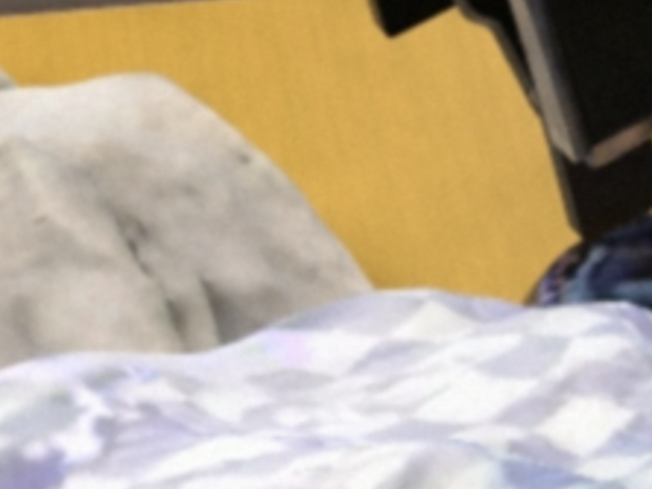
Tell me if the surface at (124,109) is farther away than the surface at (551,33).
Answer: yes
Could you tell me how far apart the surface at (19,13) and the surface at (527,121) really are? Give it in m.
Answer: 0.15 m
distance camera the surface at (527,121)
Give it in m.
Answer: 1.36 m
What is the depth value of the surface at (162,335)? Give it in m.
Answer: 1.19 m
